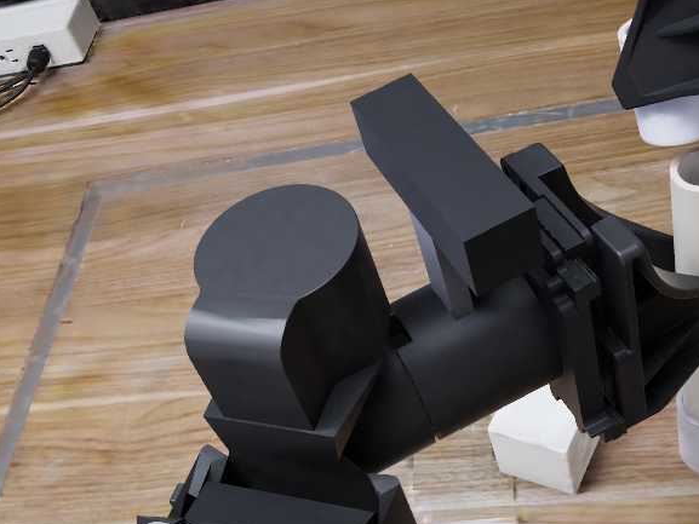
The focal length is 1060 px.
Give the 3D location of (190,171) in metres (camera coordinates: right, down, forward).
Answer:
(-0.142, -0.081, 0.951)

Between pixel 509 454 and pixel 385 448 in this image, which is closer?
pixel 385 448

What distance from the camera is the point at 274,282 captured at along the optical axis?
0.335 m

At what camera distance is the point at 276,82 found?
3.304 ft

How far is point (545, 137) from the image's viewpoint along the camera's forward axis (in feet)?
2.815

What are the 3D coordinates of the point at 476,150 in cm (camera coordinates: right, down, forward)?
(4.2, -3.6, 34.6)

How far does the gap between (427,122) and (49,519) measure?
493 mm

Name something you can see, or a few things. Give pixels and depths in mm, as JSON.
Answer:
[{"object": "white power strip box", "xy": [43, 41], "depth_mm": 1103}]

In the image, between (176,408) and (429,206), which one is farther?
(176,408)

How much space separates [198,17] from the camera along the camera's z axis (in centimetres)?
112.3

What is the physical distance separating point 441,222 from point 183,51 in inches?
31.70

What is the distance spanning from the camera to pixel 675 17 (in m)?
0.363

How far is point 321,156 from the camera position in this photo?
3.007 ft

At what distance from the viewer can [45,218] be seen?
0.962m

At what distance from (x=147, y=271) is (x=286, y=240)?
0.550 m

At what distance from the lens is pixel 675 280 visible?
0.406 meters

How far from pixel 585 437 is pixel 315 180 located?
1.185ft

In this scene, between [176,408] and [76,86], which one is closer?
[176,408]
